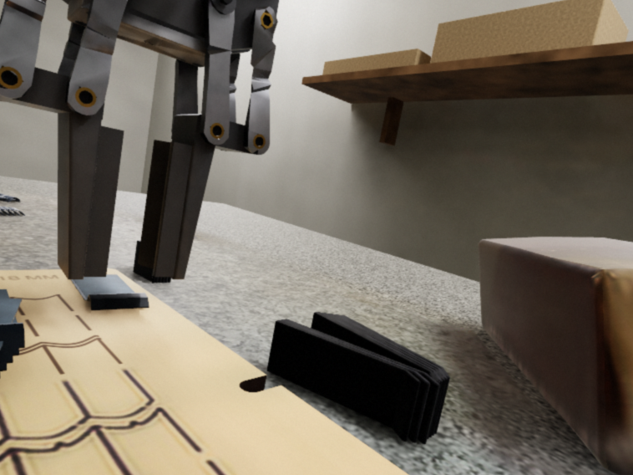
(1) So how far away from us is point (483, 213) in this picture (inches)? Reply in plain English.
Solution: Roughly 41.6 inches.
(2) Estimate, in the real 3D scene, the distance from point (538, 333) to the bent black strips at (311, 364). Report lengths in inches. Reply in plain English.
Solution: Straight line: 4.9 inches.
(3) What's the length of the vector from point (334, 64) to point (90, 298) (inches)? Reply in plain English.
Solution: About 45.9 inches.
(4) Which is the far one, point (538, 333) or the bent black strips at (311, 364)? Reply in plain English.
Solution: That's point (538, 333).
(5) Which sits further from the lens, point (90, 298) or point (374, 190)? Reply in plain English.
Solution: I'd go with point (374, 190).
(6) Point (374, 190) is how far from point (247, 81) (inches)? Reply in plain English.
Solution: About 36.8 inches, straight-line.
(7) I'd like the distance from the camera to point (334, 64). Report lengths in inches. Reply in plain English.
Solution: 47.4 inches from the camera.
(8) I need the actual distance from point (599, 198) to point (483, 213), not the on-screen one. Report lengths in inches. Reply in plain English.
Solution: approx 9.6 inches
